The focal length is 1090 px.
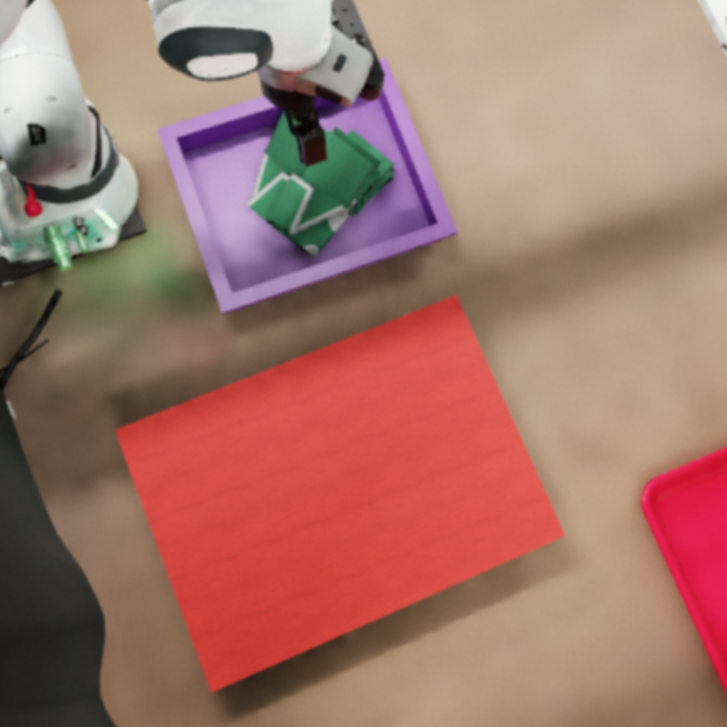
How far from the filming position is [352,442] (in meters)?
1.459

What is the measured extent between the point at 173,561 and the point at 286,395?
259 mm

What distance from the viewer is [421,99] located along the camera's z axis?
1656 millimetres

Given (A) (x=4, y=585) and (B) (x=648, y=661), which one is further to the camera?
(B) (x=648, y=661)

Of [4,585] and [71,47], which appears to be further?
[71,47]

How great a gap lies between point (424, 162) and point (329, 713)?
2.540 feet

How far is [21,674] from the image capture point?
1.145m

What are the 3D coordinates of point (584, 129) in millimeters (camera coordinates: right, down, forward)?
(340, -360, 1651)

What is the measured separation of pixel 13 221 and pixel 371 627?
73.6cm

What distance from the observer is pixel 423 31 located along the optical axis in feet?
5.518

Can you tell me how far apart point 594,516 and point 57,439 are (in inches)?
29.67

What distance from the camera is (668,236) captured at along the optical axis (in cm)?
161.4

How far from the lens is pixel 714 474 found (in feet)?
5.007

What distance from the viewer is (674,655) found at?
1476 millimetres

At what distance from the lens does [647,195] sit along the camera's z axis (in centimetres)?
162.8

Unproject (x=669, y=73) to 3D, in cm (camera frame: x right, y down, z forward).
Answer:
(48.2, -45.7, 167.6)

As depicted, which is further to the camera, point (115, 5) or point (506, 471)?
point (115, 5)
